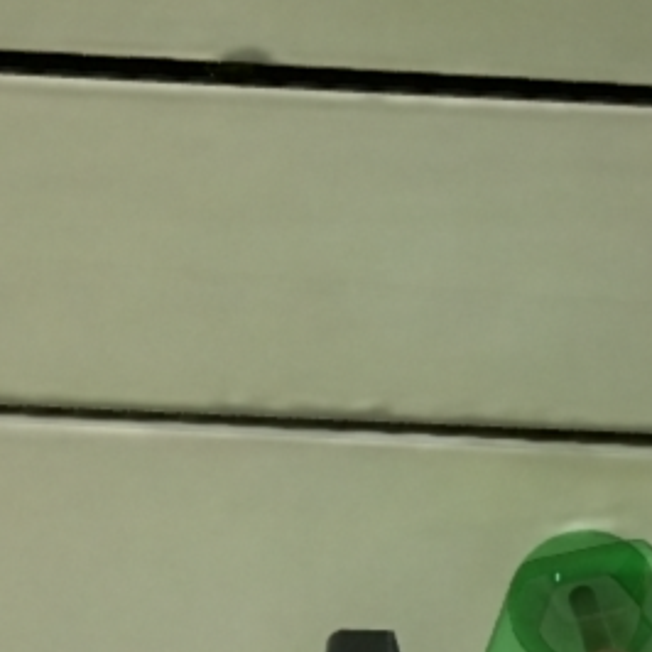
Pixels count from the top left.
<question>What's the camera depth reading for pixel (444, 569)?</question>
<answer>22.0 centimetres.</answer>
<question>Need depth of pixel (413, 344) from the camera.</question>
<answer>21.6 centimetres.</answer>
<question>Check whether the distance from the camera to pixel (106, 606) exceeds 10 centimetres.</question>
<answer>Yes.</answer>
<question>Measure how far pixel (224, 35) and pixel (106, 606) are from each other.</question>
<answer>8.1 centimetres.</answer>
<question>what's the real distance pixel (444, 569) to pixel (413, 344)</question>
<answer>3.3 centimetres.</answer>
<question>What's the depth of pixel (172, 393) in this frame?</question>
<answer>21.9 centimetres.</answer>
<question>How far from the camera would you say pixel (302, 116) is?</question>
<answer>21.1 centimetres.</answer>
